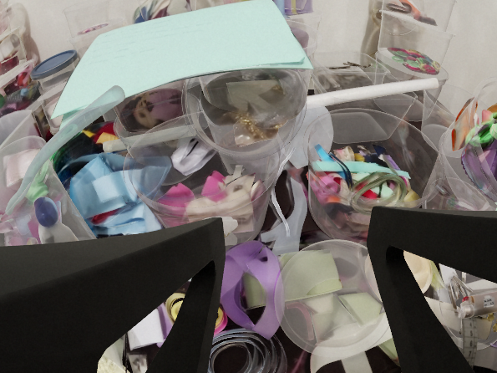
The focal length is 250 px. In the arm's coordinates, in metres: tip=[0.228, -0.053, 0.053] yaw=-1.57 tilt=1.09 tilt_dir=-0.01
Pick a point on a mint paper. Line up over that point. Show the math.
Mint paper: at (151, 55)
Going straight down, the gripper lands at: (282, 321)
Offset right in the image ≈ -0.106 m
Offset up in the image ≈ 0.149 m
Image right, in the arm's axes = (cos(yaw), sin(yaw)) = (cos(-1.57), sin(-1.57)) = (0.001, -1.000)
Image up, in the arm's axes = (-sin(yaw), cos(yaw)) = (1.000, 0.001)
Move = offset right * image right + offset up * image up = -0.106 * (0.001, -1.000) + 0.149 * (1.000, 0.001) = (0.149, 0.106) m
Goal = tip + move = (0.228, -0.053) + (0.149, 0.106) = (0.377, 0.053) m
Length of the move = sqrt(0.149^2 + 0.106^2) = 0.183 m
Lined up already (within 0.02 m)? 0.183 >= 0.02, so no
